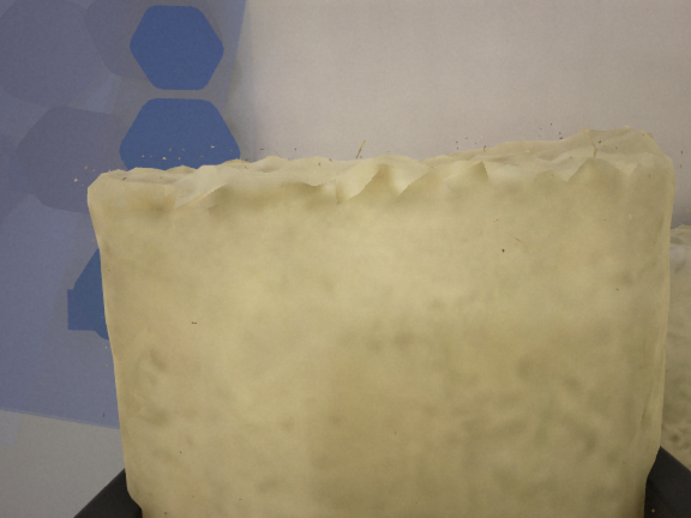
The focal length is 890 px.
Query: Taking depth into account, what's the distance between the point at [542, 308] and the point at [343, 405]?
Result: 20 mm
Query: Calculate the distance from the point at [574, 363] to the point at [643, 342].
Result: 8 mm
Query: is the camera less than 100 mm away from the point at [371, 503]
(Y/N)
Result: Y
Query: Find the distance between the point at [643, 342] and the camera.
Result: 84 mm
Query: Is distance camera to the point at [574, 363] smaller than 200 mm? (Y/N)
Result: Y
